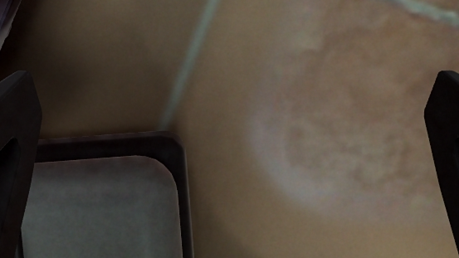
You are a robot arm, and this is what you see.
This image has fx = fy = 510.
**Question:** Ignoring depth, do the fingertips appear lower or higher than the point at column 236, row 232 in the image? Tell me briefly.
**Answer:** The fingertips are higher in the image.

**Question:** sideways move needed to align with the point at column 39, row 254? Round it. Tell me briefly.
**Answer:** Should be 6 inches left.

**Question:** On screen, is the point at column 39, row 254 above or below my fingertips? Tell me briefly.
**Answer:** The point at column 39, row 254 appears below the fingertips in the photo.

